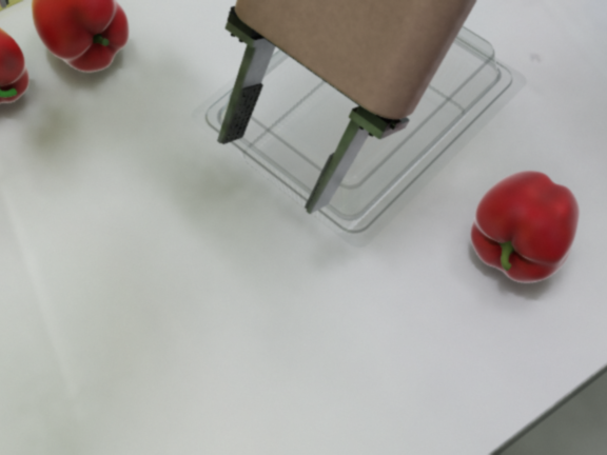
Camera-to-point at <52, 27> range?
About 67.9 centimeters.
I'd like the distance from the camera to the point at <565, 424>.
About 134.4 centimeters.
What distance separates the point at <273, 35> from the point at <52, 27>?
About 25.4 centimeters.
